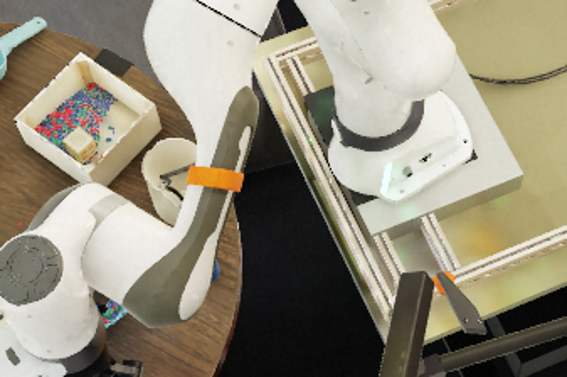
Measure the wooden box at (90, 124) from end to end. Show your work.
Real size ≈ 14.5 cm
Opposite edges: (48, 84), (129, 161)
Size in the image = √((129 − 48)² + (161 − 84)²) = 112 px
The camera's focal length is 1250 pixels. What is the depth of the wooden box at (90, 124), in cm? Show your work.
Depth = focal length × real size / size in the image = 1250 × 14.5 / 112 = 161.8 cm
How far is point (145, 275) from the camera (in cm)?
123.6
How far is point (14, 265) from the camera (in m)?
1.20
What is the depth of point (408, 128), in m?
1.80
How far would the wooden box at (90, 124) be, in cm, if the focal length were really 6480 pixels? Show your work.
Depth = focal length × real size / size in the image = 6480 × 14.5 / 112 = 838.9 cm
